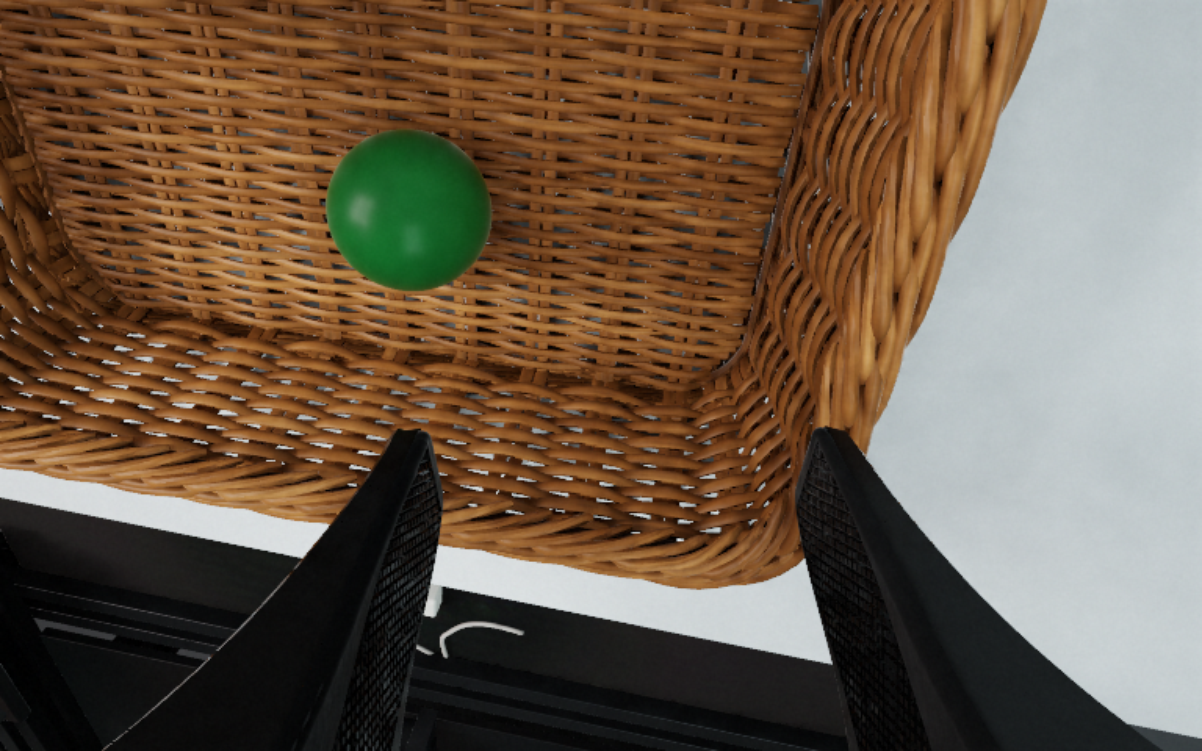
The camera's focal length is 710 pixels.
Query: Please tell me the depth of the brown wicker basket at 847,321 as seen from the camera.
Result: 15.5 cm
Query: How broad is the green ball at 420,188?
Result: 4.1 cm
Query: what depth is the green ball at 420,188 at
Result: 17.3 cm
